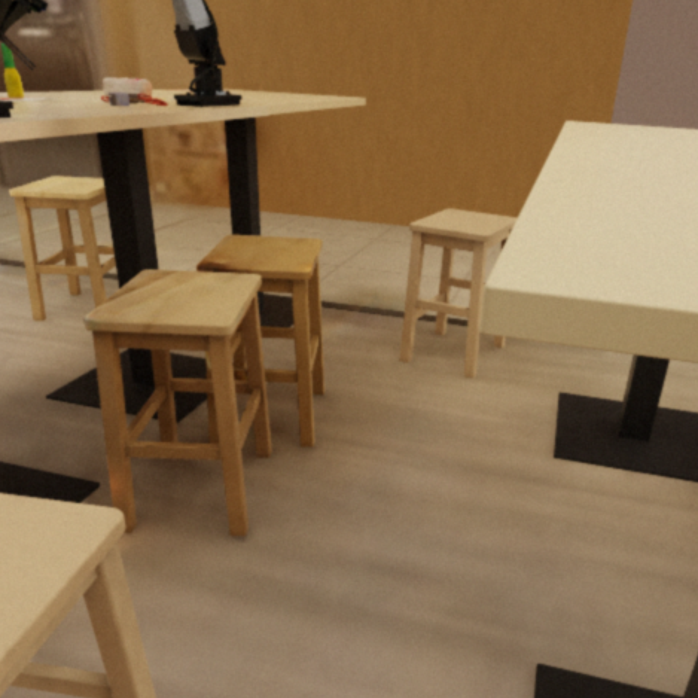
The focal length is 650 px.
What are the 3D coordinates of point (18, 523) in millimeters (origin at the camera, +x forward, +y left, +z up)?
(625, 305, -165)

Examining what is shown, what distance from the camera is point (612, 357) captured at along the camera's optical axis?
2.157 m

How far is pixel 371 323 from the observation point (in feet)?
7.939

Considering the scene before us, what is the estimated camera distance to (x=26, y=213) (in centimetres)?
224.4

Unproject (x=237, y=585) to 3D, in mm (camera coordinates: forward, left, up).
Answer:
(1155, 194, -427)

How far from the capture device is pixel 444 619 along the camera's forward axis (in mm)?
1073

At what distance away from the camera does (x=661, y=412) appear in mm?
1768

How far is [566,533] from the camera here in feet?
4.220

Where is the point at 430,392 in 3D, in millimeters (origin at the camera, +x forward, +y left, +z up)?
(1893, -250, -133)

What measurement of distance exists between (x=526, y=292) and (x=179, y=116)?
1.228 m

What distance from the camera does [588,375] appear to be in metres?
2.017

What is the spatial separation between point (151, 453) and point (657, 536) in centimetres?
102.4

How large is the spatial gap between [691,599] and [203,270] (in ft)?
3.845

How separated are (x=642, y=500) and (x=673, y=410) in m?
0.507

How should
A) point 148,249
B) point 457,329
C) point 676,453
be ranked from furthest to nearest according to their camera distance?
point 457,329
point 148,249
point 676,453

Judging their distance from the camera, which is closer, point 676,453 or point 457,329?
point 676,453

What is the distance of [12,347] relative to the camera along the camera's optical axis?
84.71 inches

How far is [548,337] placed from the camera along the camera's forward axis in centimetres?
31.0

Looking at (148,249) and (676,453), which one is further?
(148,249)

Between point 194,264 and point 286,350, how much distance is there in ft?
3.710

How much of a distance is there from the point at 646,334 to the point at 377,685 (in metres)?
0.844

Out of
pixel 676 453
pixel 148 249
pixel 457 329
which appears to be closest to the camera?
pixel 676 453
